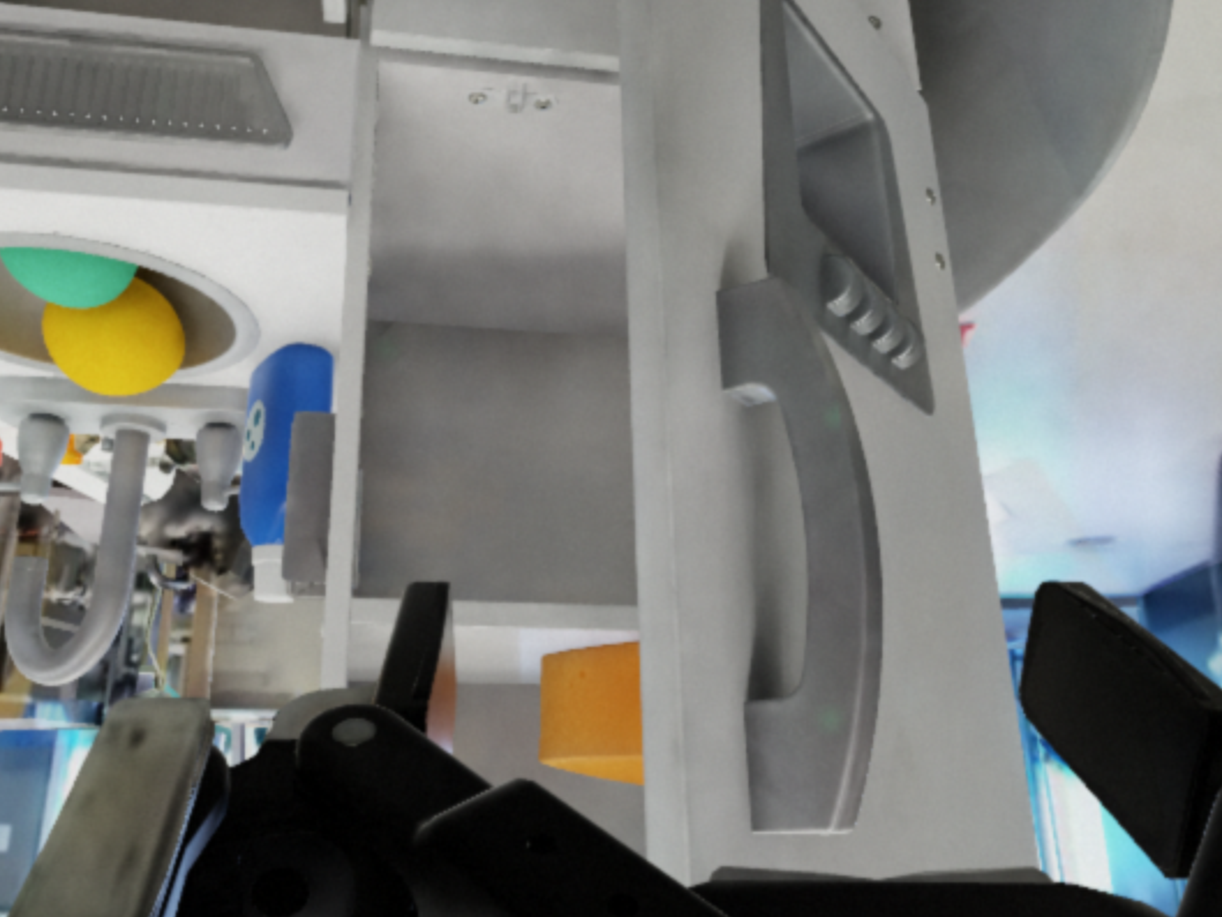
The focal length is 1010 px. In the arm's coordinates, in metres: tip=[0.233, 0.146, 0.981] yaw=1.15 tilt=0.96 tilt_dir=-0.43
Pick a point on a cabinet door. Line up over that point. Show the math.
Cabinet door: at (805, 749)
Going straight down, the gripper lands: above the image
Error right in the image ≈ 0.025 m
Error up in the image ≈ -0.053 m
Image right, in the arm's axes = (cos(yaw), sin(yaw)) = (cos(1.15), sin(1.15)) = (0.408, 0.913)
Image up, in the arm's axes = (-sin(yaw), cos(yaw)) = (-0.913, 0.408)
Move = error right * image right + error up * image up = 0.025 * (0.408, 0.913) + (-0.053) * (-0.913, 0.408) = (0.059, 0.001) m
New position = tip + move = (0.233, 0.146) + (0.059, 0.001) = (0.292, 0.147) m
Distance to move = sqrt(0.059^2 + 0.001^2) = 0.059 m
Lined up before the move (within 0.02 m)? 0.059 >= 0.02, so no
